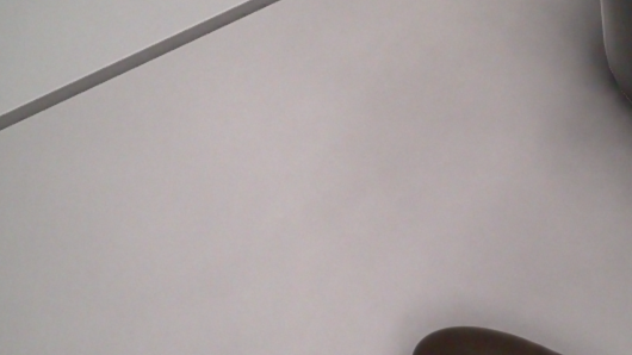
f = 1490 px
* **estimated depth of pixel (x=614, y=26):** 394 mm
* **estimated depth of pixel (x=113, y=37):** 450 mm
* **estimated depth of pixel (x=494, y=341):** 339 mm
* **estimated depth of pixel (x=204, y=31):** 453 mm
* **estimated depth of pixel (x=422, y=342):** 348 mm
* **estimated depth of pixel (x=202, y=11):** 452 mm
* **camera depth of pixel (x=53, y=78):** 442 mm
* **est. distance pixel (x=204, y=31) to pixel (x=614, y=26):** 127 mm
